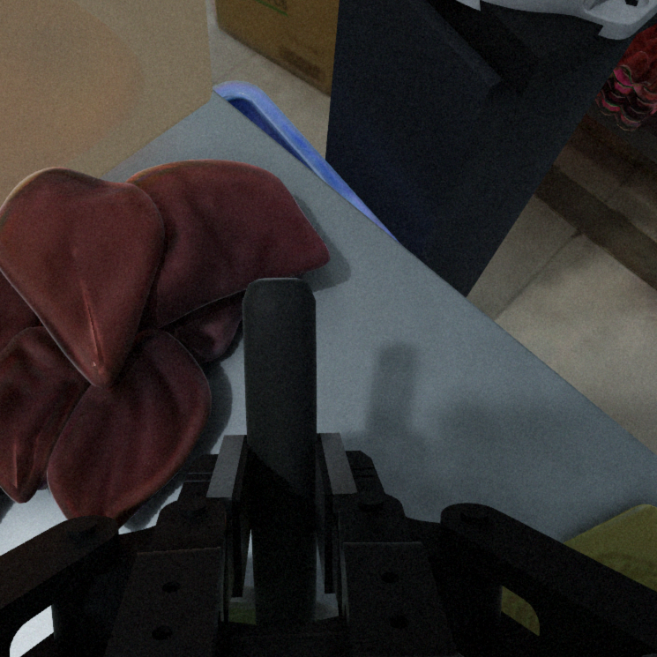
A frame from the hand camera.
Which is farther out, pixel <336, 126> or pixel <197, 435>? pixel <336, 126>
Which is farther out, pixel <577, 490> or pixel <594, 587>? pixel <577, 490>
Which is farther out, pixel <134, 577> or pixel <507, 0>? pixel <507, 0>
Pixel <419, 144> is how far from the camera, in centimetres? 42.5
